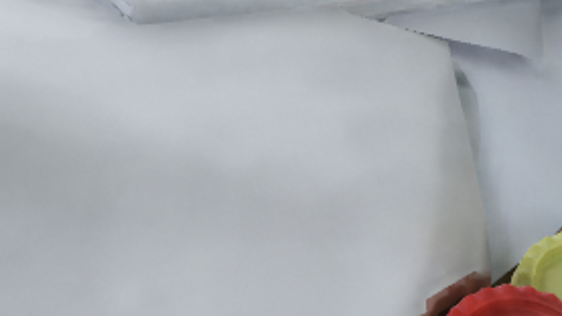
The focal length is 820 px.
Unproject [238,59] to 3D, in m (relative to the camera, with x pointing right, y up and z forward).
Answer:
(-0.009, 0.021, 0.177)

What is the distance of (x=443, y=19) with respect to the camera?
20.8 centimetres

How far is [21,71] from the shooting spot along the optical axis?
0.504ft

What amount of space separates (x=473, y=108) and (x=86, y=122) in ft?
0.299

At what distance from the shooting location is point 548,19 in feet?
0.732

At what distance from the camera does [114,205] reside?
147 millimetres

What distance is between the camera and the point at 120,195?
147mm

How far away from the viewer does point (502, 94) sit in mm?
198

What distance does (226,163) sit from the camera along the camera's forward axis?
0.502ft

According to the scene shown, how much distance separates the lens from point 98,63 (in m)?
0.164

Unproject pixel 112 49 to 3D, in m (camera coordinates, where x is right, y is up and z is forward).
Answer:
(-0.035, 0.023, 0.170)

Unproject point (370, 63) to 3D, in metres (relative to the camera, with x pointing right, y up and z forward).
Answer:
(0.020, 0.022, 0.185)

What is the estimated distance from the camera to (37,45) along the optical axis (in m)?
0.163
